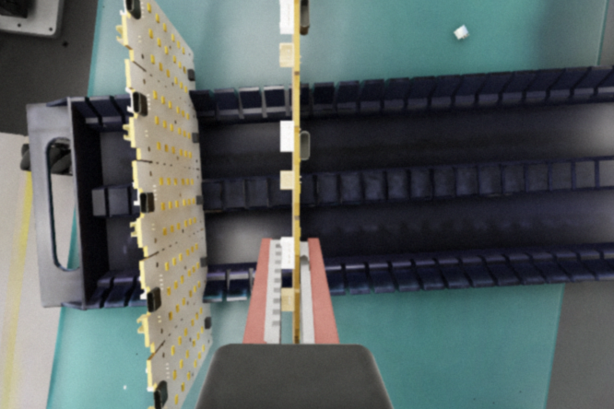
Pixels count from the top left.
Query: Figure out whether the long black slotted rack near (513, 204) lies left or right of the hand.
Result: right
Query: 80 millimeters forward along the gripper axis — would that still leave it short of the long black slotted rack near (513, 204)? (Y/N)
Result: Y
